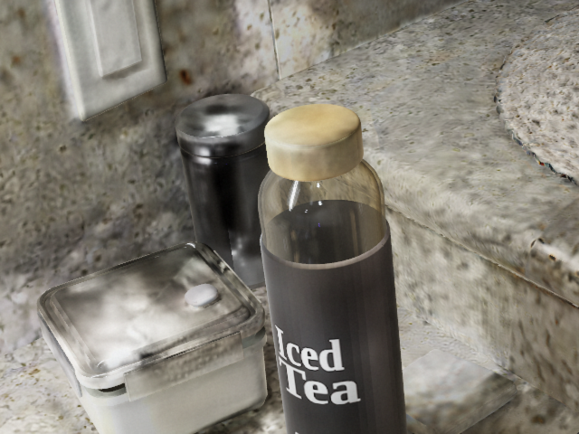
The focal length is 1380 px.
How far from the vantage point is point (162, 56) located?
0.952m

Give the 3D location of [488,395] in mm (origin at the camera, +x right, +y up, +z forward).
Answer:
(122, -110, 849)

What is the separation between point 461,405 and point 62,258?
30.5 cm

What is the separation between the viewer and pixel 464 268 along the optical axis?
882 mm

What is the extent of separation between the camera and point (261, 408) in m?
0.884

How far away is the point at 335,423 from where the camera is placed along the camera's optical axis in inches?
30.25

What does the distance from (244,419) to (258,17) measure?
0.299m

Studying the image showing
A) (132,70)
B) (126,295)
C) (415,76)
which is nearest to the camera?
(126,295)

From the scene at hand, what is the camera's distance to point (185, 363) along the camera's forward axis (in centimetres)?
82.9

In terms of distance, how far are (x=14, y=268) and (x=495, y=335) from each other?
0.329m

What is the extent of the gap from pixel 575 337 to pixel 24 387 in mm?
369

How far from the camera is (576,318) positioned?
0.808 m

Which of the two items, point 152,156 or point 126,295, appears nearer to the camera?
point 126,295

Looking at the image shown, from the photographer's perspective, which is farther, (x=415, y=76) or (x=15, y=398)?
(x=415, y=76)

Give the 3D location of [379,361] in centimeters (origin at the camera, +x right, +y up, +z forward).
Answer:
(4.9, -7.9, 75.7)

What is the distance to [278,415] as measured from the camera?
87.5 centimetres

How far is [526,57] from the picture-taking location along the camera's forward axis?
1003mm
